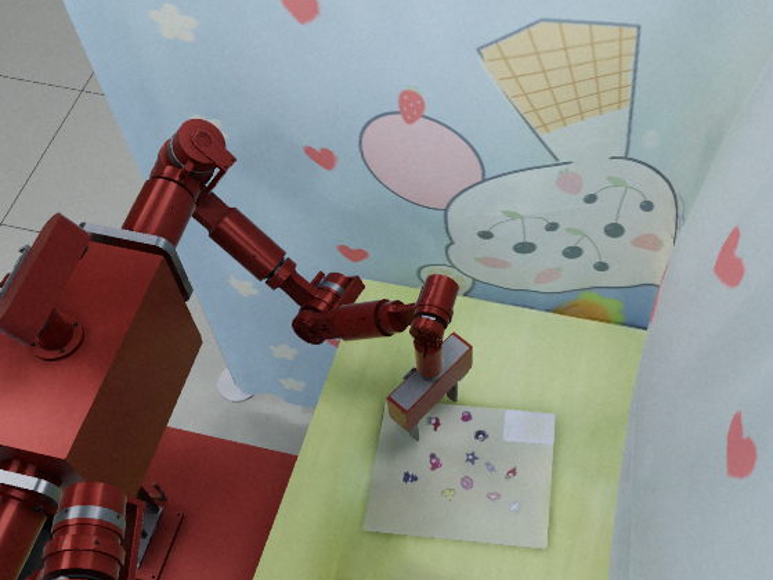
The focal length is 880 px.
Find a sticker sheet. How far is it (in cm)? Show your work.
Location: (470, 523)
Opposite edges: (373, 463), (551, 481)
Size in pixels = sqrt((551 - 373)^2 + (481 - 463)^2) = 179 px
Actual size ≈ 31.9 cm
Distance = focal length * actual size / size in pixels = 880 * 31.9 / 179 = 156.8 cm
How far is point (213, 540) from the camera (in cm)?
199.5
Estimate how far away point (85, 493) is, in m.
0.847
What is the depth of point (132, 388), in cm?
116.8
